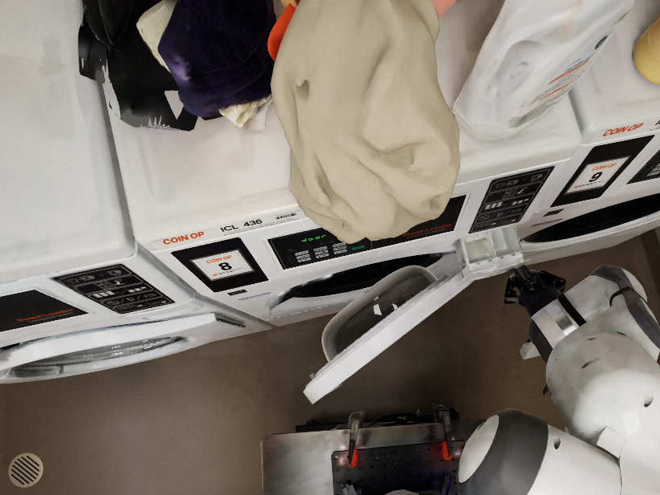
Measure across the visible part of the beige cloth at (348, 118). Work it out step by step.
Physical size ≈ 20.3 cm
Edge pixels: (283, 130), (445, 101)
Size in the image = √((445 − 283)² + (130 − 101)²) = 165 px
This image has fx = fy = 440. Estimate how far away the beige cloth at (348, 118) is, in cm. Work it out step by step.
Depth = focal length × physical size ÷ size in the image = 440 × 20.3 ÷ 165 = 54.1 cm
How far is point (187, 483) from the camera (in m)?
1.695
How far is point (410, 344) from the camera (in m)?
1.781
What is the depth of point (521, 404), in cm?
176.9
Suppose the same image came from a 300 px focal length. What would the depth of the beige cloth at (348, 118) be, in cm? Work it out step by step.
Depth = focal length × physical size ÷ size in the image = 300 × 20.3 ÷ 165 = 36.9 cm
